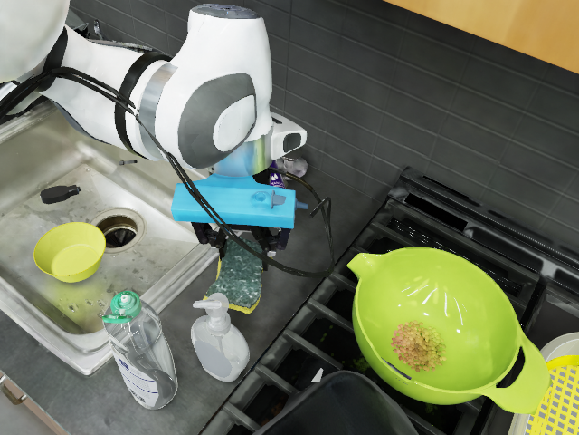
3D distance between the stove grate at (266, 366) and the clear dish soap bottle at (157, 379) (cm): 13
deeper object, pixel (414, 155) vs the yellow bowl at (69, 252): yellow bowl at (69, 252)
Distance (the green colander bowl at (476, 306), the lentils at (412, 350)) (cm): 10
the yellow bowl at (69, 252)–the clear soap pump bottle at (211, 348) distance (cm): 48
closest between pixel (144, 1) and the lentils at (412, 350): lentils at (412, 350)
